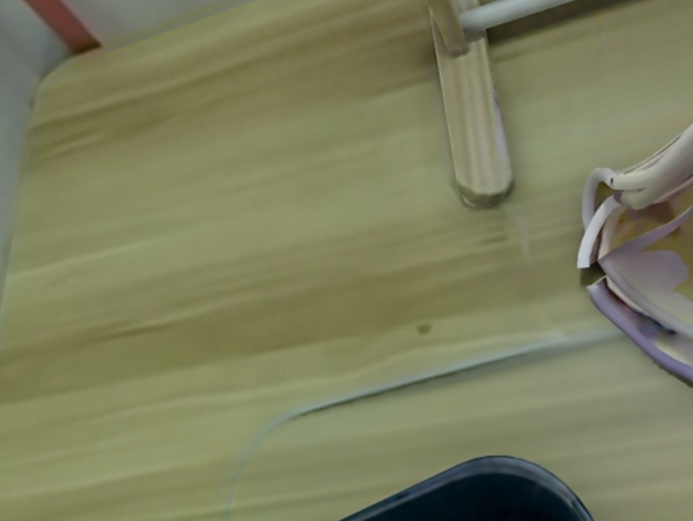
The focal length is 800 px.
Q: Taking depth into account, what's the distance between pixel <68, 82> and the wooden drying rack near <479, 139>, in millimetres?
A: 343 mm
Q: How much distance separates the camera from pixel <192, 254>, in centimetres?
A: 49 cm
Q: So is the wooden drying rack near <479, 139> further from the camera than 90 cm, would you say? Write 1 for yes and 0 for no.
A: 0
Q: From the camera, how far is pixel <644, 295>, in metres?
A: 0.36 m
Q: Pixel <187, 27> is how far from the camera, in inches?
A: 23 in
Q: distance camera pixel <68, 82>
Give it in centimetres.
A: 62 cm
